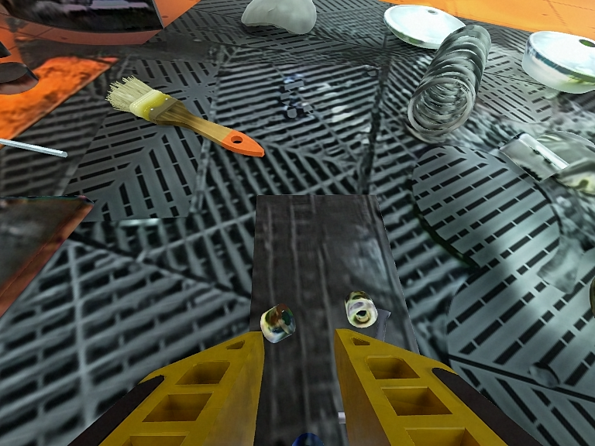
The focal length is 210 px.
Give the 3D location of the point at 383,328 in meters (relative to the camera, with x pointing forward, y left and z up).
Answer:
(0.133, -0.054, -0.066)

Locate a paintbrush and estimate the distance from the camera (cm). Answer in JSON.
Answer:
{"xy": [159, 110], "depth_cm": 21.1}

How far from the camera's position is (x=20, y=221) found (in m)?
0.150

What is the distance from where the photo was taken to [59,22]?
0.236 m

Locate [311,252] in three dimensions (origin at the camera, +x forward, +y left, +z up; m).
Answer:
(0.160, -0.010, -0.022)

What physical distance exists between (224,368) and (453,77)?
27.5 cm

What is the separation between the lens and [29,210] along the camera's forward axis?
154 mm

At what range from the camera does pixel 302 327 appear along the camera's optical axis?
0.136m

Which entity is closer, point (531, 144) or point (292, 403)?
point (292, 403)

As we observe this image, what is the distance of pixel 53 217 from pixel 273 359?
0.185 metres

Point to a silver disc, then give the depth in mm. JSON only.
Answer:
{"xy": [550, 67], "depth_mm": 292}

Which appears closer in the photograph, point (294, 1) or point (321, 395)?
point (321, 395)

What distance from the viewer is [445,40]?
272 mm

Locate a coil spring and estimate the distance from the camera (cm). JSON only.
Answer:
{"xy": [451, 83], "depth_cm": 19.2}

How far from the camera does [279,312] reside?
123 millimetres

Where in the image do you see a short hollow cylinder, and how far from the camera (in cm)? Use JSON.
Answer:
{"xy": [280, 327], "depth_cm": 11.7}

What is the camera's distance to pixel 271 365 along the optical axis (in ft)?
0.412

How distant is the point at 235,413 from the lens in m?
0.054

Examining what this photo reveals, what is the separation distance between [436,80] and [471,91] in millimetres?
31

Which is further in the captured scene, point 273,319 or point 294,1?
point 294,1

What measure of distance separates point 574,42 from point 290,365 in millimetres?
538

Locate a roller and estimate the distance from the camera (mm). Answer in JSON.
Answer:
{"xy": [353, 301], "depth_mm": 129}
